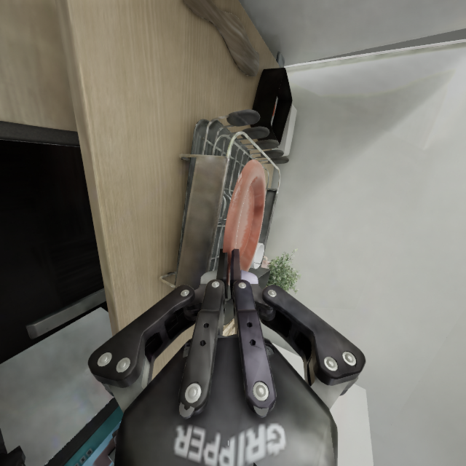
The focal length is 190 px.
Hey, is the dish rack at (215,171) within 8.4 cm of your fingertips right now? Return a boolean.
false
